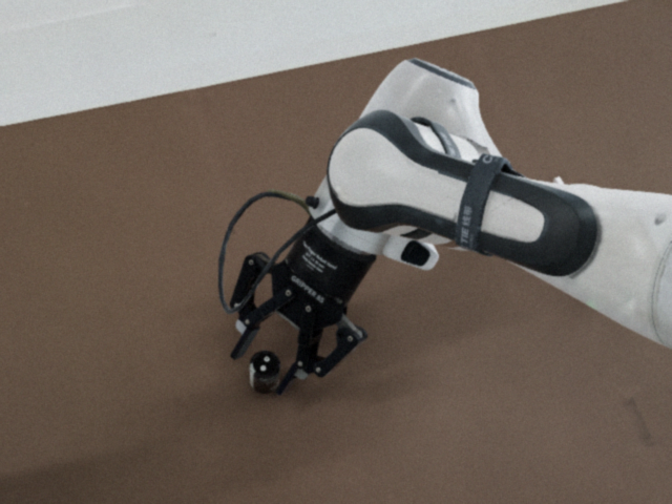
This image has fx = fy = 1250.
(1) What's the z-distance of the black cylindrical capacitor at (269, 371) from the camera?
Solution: The depth is 1.23 metres.
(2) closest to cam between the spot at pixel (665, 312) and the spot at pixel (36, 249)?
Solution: The spot at pixel (665, 312) sits closer.
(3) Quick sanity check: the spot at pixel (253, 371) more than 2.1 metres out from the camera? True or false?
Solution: False.
